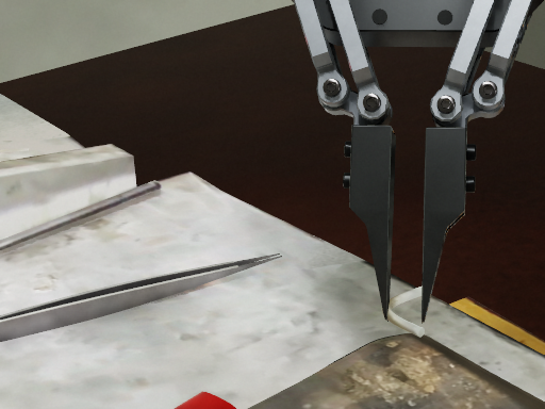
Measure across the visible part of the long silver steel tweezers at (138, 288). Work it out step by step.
Real size ≈ 1.1 cm
Opposite edges: (136, 279), (142, 304)
Apparent size = √((142 − 136)² + (304 − 279)²) = 26 px
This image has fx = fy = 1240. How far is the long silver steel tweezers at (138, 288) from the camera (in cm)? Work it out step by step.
Depth = focal length × real size / apparent size = 1240 × 1.1 / 26 = 52.5 cm
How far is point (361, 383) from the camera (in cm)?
40.6
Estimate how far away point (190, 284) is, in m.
0.52
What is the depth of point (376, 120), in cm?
38.7
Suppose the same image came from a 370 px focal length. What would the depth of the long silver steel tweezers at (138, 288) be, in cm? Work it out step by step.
Depth = focal length × real size / apparent size = 370 × 1.1 / 26 = 15.7 cm
